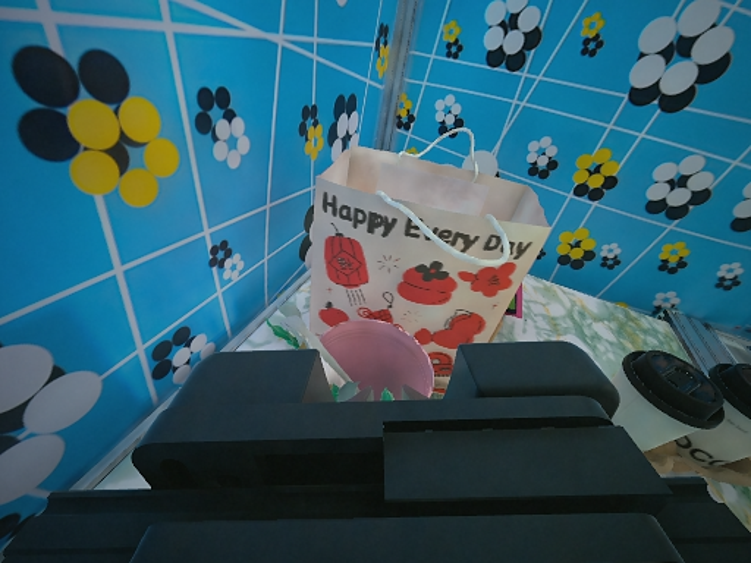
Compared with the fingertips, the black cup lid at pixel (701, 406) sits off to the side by 30.5 cm right.
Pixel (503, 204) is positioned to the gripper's right.
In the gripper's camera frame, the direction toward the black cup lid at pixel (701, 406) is down.
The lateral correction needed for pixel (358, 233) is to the left.
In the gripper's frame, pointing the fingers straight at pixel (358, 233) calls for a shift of 2.2 cm left and 2.0 cm up.
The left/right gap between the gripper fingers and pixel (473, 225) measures 7.5 cm right.
